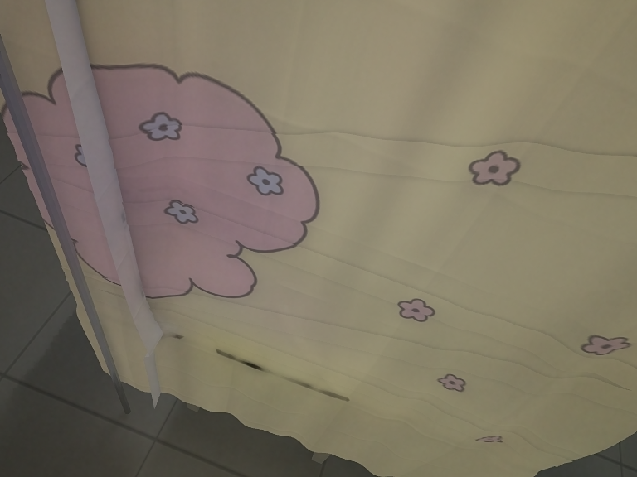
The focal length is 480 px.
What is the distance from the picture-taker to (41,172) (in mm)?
737

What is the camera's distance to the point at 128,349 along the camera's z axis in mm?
1254

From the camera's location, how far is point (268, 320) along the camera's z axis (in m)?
0.981

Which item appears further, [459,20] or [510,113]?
[510,113]

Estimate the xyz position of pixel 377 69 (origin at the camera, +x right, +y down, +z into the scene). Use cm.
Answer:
(6.7, -19.1, 53.7)

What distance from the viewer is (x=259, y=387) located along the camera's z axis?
1.237 meters

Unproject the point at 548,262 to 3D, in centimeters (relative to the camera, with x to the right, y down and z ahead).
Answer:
(32.8, 3.5, 67.7)

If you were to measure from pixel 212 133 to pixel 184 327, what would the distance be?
0.590 m

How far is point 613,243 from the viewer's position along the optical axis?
0.620 m

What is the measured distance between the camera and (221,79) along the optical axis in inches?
23.68

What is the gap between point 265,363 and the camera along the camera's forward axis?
3.755ft

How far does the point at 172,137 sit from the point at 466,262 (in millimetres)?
479

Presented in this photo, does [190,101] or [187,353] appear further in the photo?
[187,353]

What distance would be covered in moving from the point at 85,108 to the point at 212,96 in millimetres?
160

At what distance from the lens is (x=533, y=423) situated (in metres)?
1.007

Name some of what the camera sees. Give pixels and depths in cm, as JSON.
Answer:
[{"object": "pale grey strip", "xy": [125, 254], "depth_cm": 87.2}]

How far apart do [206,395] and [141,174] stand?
853mm

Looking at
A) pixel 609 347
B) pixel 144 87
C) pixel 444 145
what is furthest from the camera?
pixel 609 347
